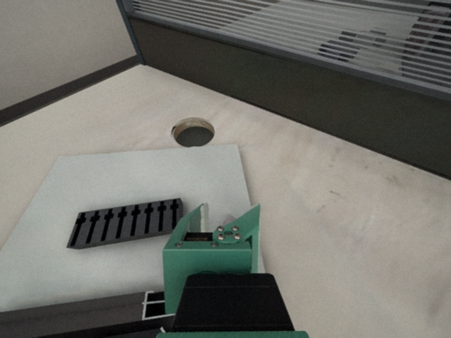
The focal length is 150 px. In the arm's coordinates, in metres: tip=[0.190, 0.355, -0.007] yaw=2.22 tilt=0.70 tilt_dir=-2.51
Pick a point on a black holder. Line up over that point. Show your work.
Black holder: pixel (146, 220)
Spot straight below the gripper: (224, 225)
Gap right in the picture ≈ -0.090 m
Gap up in the picture ≈ 0.002 m
Picture right, in the arm's axes = (cos(yaw), sin(yaw)) = (cos(2.22), sin(2.22)) = (-0.605, 0.797)
Picture up, in the arm's axes = (-sin(yaw), cos(yaw)) = (-0.797, -0.605)
Move = gap right × picture right + gap up × picture up = -0.090 × (-0.605, 0.797) + 0.002 × (-0.797, -0.605) = (0.053, -0.073) m
Target = tip + move = (0.190, 0.355) + (0.053, -0.073) = (0.243, 0.282) m
Distance to move = √(0.053² + (-0.073)²) = 0.090 m
Lined up to begin with (within 0.02 m)? 0.090 ≥ 0.02, so no
